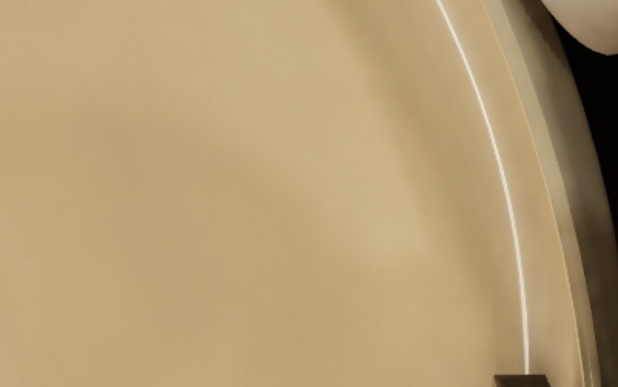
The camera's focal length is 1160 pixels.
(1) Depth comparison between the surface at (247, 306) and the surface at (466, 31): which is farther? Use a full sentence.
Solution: Checking the surface at (247, 306) against the surface at (466, 31), the farther from the camera turns out to be the surface at (247, 306).
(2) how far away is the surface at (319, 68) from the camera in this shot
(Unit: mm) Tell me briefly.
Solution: The scene depth at the surface at (319, 68) is 186 mm.
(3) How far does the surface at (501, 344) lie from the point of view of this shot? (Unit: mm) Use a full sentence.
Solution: From the viewpoint of this photo, the surface at (501, 344) is 180 mm away.
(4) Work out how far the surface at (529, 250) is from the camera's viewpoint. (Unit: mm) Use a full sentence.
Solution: The camera sees the surface at (529, 250) at a depth of 173 mm.
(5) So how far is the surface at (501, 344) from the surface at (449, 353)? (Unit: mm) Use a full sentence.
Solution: A straight line from the surface at (501, 344) to the surface at (449, 353) would be 9 mm long.
